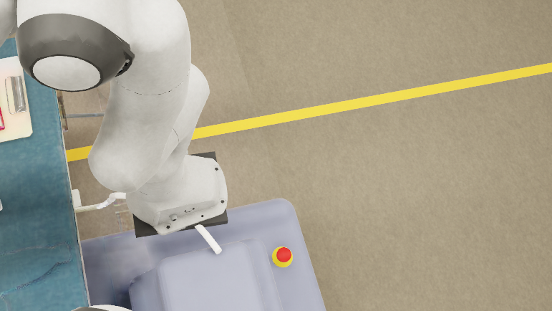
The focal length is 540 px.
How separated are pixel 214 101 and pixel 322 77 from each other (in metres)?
0.467

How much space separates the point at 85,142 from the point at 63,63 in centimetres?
154.3

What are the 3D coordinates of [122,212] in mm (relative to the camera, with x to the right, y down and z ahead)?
(-546, 203, 1900)

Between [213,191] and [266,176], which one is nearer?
[213,191]

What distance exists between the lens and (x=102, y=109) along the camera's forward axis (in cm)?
205.6

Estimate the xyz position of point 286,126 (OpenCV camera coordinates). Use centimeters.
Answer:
(3.9, -11.4, 215.2)

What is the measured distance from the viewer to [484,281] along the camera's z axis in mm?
2012

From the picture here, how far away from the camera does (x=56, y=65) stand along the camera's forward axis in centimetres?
53.0

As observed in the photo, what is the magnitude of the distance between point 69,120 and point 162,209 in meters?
1.102

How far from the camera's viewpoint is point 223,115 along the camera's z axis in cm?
212.8

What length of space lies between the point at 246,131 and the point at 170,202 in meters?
1.048

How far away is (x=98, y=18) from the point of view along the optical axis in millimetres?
545

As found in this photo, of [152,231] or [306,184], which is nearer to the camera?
[152,231]

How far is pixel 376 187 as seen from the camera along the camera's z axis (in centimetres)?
210.3

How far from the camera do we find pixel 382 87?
7.559 feet

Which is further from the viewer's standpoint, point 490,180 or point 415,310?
point 490,180

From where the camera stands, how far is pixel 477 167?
2212mm

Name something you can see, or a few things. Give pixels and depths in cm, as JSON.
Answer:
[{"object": "cream clipboard", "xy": [3, 72], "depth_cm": 127.0}]
